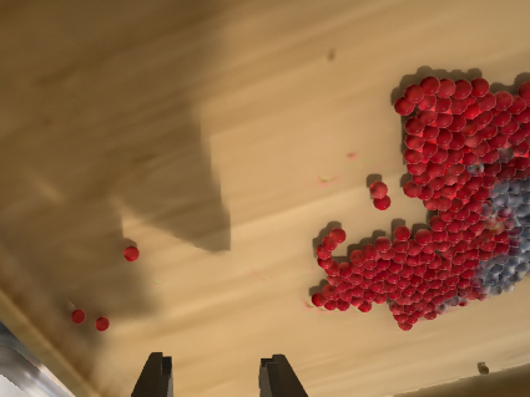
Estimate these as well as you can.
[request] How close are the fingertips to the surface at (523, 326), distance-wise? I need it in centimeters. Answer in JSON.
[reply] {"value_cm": 10.2}
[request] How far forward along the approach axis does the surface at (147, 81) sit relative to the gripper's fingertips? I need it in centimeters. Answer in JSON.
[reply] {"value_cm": 2.5}
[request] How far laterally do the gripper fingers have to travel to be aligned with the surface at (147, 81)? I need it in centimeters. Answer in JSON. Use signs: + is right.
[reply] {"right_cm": -1.5}
